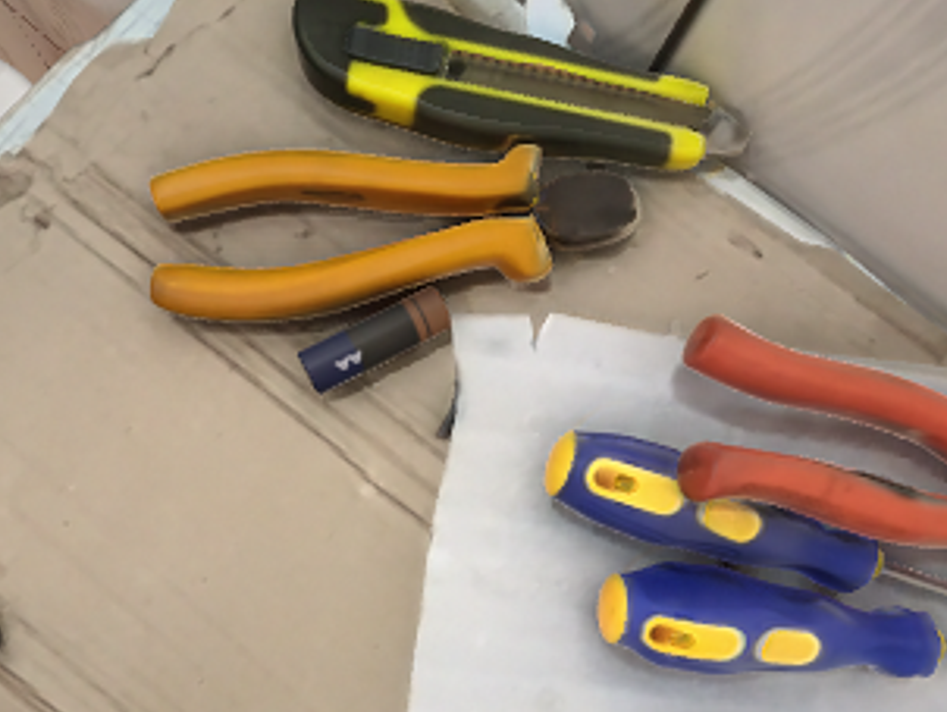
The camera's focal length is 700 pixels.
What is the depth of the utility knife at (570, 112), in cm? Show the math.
True span ≈ 15.4 cm
Endpoints: (294, 32), (722, 156)
Apparent span = √((722 - 294)² + (156 - 32)²) = 446 px
Depth = focal length · true span / apparent span = 700 · 15.4 / 446 = 24.2 cm
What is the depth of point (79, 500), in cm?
22.4
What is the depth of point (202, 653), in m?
0.220
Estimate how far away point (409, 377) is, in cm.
23.9
